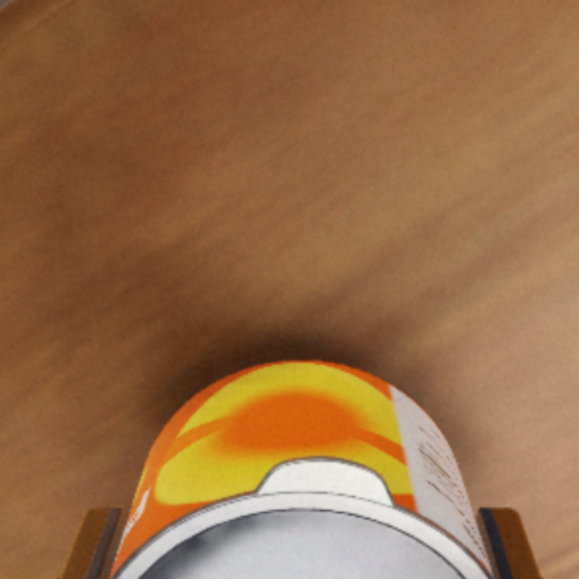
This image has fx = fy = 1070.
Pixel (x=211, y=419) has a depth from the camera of 182 mm.
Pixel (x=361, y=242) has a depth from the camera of 209 mm.
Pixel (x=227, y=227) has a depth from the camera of 209 mm.
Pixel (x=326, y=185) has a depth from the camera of 206 mm.
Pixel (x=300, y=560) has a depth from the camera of 157 mm.
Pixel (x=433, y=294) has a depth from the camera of 212 mm.
